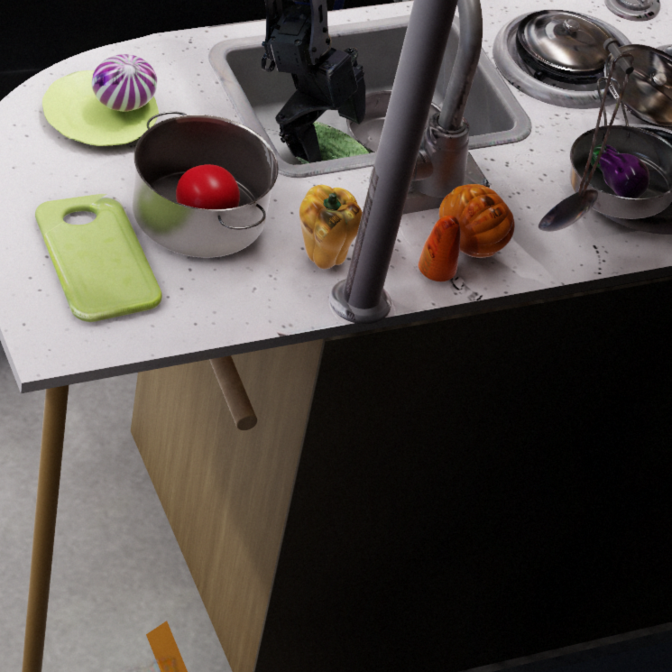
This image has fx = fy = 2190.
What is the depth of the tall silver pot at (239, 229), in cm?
172.6
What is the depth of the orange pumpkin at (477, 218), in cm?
172.9
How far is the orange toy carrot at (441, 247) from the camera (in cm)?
170.3
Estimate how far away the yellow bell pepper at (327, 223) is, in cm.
173.0
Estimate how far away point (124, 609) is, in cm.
214.3
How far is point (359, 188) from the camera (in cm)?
181.4
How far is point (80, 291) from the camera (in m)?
1.68
